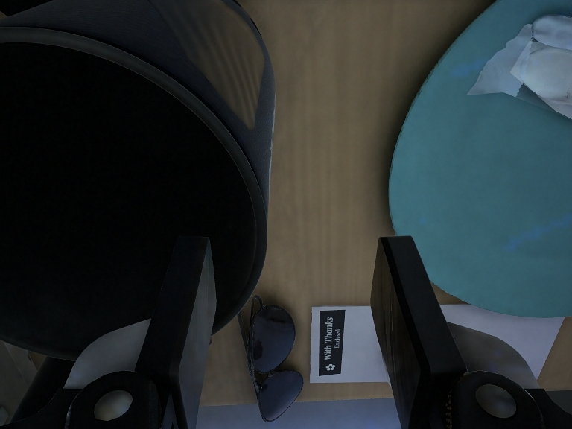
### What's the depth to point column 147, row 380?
The depth is 6.5 cm.

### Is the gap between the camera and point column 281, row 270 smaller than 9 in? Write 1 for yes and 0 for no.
0

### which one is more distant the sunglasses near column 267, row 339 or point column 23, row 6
The sunglasses near column 267, row 339 is the more distant one.

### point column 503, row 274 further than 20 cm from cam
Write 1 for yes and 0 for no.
1

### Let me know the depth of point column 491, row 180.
The camera is 31.0 cm from point column 491, row 180.

